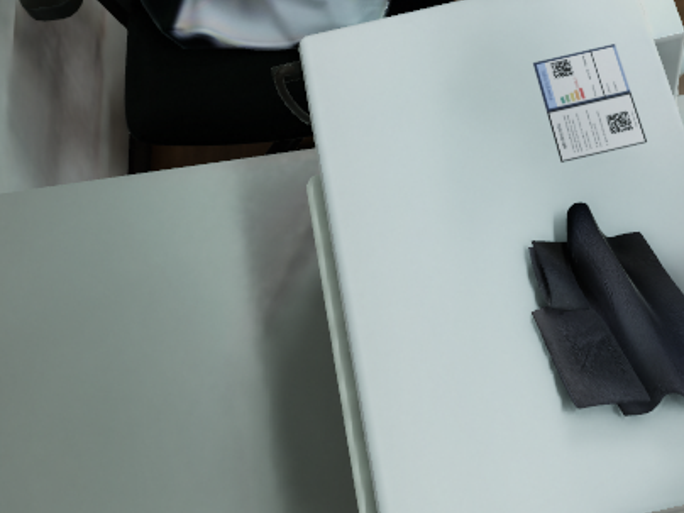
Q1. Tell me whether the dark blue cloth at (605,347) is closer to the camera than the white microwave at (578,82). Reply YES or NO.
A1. YES

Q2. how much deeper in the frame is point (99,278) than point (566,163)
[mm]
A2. ~360 millimeters

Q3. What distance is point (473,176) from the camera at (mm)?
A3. ~710 millimeters

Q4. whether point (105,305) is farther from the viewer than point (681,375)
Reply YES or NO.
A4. YES

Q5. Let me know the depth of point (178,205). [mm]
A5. ~1076 millimeters

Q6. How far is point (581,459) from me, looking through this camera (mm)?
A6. ~600 millimeters

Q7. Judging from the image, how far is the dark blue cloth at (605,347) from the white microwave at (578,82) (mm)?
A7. ~224 millimeters

